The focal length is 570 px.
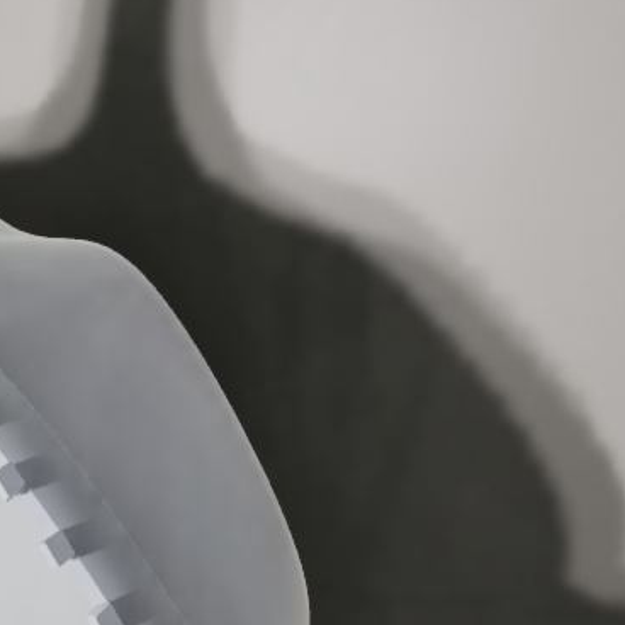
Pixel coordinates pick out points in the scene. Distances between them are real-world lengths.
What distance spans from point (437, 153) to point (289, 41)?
4.0 cm

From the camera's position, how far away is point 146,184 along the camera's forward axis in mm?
142

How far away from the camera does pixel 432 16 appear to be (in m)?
0.106

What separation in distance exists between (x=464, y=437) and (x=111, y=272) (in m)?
0.085

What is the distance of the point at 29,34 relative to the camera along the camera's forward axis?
14.0 centimetres

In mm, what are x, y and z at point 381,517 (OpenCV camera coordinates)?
(16, 47, 147)

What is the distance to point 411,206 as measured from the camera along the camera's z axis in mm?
120

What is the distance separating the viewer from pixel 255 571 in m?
0.081

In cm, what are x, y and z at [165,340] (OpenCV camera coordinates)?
(-2.4, 0.4, 8.9)

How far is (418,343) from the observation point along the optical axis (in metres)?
0.129

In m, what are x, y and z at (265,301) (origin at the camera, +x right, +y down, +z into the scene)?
(-0.012, -0.004, 0.140)

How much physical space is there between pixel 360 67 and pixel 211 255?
0.191 feet

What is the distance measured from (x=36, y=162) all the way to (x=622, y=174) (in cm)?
14.5

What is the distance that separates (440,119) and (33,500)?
0.096 metres

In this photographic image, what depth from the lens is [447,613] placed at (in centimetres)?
14.8

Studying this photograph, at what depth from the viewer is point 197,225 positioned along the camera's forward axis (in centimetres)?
14.0

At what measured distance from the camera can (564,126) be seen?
10.5 cm
